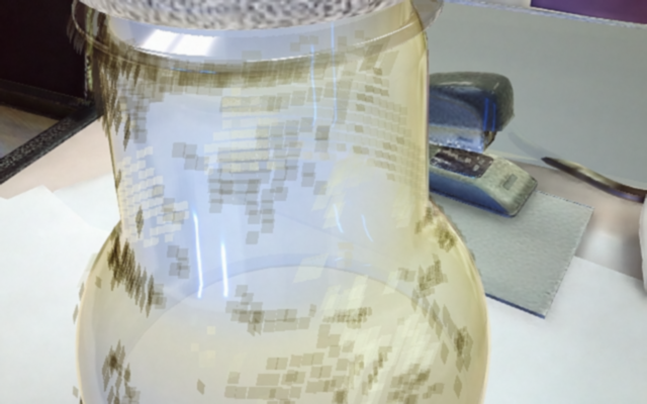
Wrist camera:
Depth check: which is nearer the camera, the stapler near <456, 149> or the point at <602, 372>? point at <602, 372>
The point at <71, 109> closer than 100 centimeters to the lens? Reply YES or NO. YES
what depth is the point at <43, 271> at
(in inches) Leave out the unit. 11.9
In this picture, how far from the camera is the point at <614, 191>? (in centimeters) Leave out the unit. 34.1
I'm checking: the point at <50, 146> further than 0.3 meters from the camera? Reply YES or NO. YES
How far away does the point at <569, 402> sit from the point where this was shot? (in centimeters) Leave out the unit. 24.0
